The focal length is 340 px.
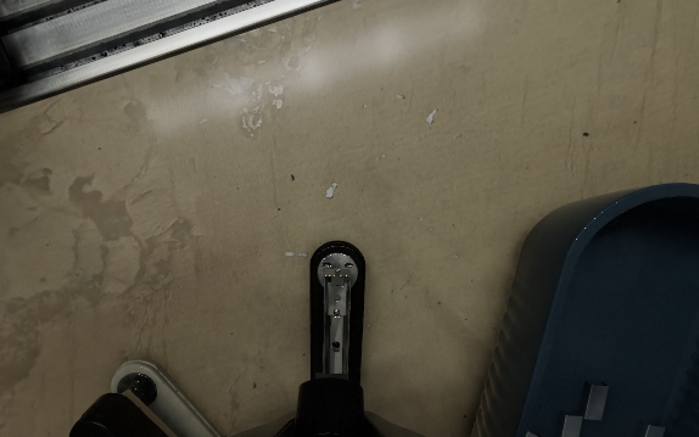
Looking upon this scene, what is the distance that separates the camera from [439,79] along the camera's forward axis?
0.727 ft

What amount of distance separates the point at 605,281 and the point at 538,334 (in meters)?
0.101

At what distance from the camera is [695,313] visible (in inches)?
9.46

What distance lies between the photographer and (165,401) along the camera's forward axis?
0.223 meters

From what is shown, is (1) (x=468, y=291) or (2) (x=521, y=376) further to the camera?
(1) (x=468, y=291)

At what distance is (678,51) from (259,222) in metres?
0.287

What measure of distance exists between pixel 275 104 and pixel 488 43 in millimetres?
139

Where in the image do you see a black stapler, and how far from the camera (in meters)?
[334, 349], 0.205 meters

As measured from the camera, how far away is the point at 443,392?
0.790 ft

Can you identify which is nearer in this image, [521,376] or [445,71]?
[521,376]

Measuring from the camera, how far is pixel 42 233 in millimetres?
219

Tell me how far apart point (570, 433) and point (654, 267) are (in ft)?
0.429

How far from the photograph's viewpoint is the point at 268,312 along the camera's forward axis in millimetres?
230

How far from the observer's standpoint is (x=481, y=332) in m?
0.238

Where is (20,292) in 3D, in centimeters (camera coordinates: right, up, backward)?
(-23.1, -5.2, -22.2)

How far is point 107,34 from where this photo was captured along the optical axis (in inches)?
8.35

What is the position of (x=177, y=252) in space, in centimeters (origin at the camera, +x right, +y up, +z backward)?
(-11.9, -2.4, -22.4)
